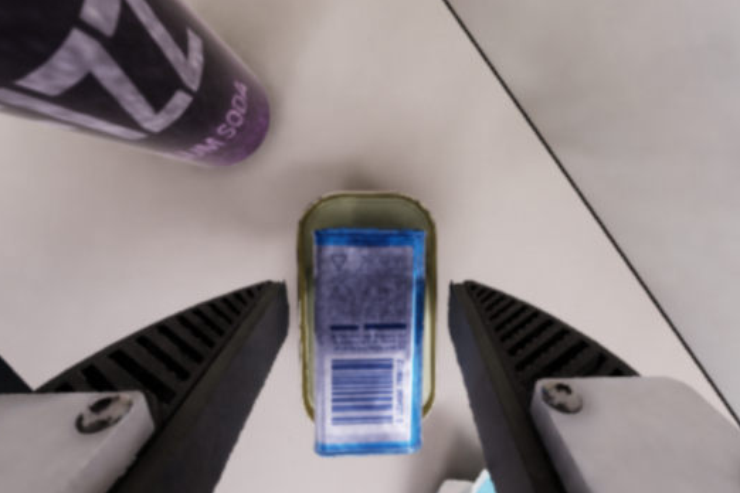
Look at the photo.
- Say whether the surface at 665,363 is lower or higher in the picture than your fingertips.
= lower
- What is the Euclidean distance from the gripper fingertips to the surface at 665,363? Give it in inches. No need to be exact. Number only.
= 8
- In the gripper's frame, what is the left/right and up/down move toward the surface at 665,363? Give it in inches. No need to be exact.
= 7 to the right / 3 down
